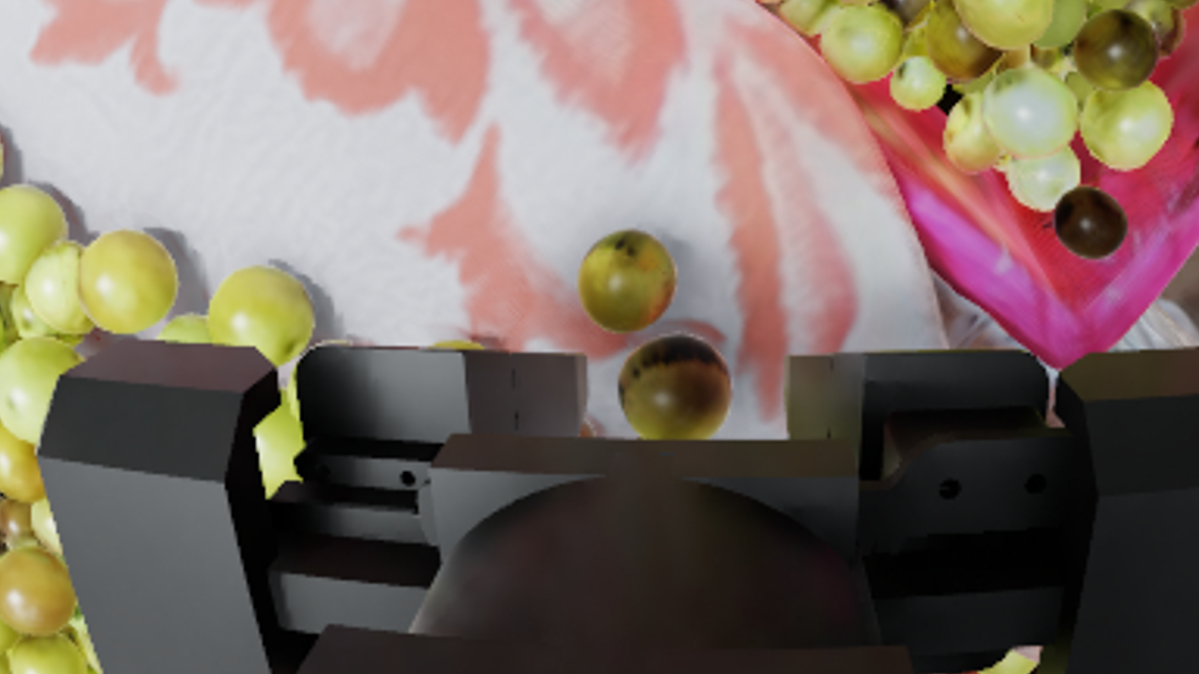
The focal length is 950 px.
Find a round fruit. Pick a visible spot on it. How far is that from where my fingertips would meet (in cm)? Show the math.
Where the fingertips would meet: at (685, 372), depth ≈ 20.8 cm
Round fruit: at (666, 376), depth ≈ 24.7 cm
Ahead = object depth - fingertip depth = 24.7 - 20.8 = 3.9 cm
Right of the fingertips ≈ -0.7 cm
Down from the fingertips ≈ 0.8 cm
Total distance = sqrt(ahead^2 + right^2 + down^2) = sqrt(3.9^2 + (-0.7)^2 + 0.8^2) = 4.0 cm
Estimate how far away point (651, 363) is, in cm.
25.0
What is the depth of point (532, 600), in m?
0.08
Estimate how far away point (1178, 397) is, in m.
0.11
